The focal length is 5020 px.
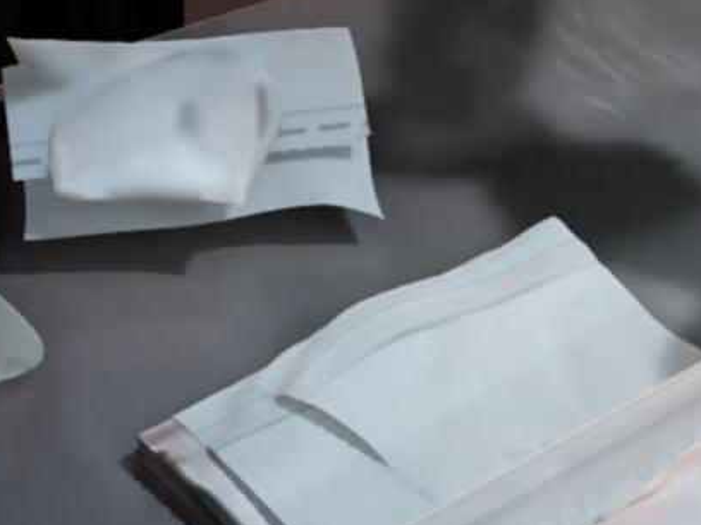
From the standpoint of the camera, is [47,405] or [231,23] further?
[231,23]

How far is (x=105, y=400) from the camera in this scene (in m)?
2.080

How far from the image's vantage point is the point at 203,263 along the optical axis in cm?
215.3

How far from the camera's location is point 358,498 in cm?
200.8

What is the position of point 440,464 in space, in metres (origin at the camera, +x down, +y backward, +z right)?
(0.081, -2.023, 0.036)

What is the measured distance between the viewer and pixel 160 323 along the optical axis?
6.957ft

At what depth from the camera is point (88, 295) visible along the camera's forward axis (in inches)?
84.06

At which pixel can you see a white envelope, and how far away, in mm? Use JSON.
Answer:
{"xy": [323, 158], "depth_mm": 2169}

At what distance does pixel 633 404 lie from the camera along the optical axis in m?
1.901

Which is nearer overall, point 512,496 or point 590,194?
point 512,496

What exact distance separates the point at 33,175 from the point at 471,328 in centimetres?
20.6

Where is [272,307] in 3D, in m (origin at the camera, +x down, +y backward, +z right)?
(0.019, -2.129, -0.033)

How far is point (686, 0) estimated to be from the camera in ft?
7.569

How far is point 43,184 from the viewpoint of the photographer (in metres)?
2.162

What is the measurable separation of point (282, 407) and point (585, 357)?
0.130 meters

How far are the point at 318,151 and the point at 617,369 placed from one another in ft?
0.594

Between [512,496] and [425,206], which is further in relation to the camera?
[425,206]

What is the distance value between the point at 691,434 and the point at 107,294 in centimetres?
32.8
